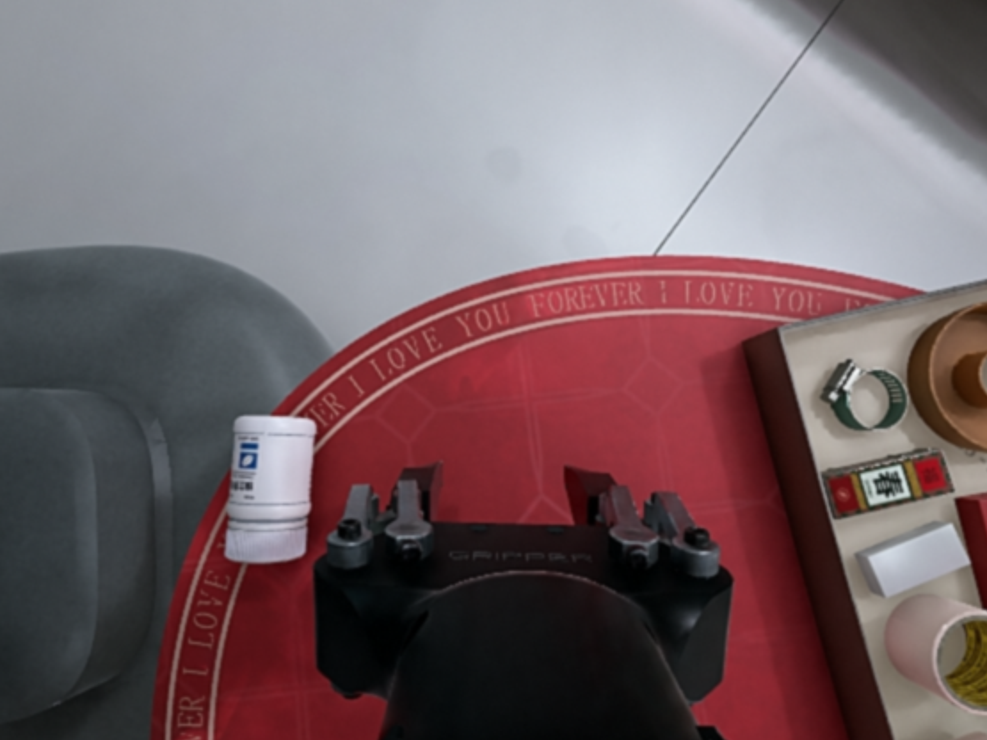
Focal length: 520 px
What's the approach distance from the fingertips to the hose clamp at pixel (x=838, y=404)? 0.061 m.
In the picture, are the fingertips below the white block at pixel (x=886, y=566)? No.
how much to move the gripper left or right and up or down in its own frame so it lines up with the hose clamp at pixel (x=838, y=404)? 0.187 m right / 0.019 m up.
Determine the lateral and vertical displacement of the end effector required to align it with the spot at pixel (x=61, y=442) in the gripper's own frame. 0.316 m left / 0.024 m down.
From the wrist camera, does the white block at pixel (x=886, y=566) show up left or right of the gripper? Right.
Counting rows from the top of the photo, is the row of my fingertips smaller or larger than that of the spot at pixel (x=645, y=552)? Smaller.
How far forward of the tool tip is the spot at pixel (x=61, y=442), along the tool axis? 0.142 m.
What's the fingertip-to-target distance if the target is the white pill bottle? 0.120 m.
